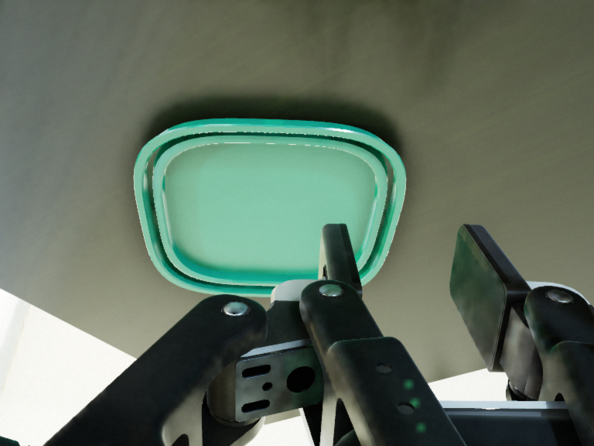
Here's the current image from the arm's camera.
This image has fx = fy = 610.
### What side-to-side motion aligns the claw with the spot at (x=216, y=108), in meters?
That's 0.051 m to the left.

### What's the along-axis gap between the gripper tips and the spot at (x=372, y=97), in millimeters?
That'd be 28 mm.

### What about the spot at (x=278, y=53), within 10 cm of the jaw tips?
Yes

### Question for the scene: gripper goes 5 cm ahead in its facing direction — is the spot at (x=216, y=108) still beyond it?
No

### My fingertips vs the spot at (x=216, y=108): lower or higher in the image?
The fingertips are lower in the image.

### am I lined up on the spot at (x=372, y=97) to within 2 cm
No

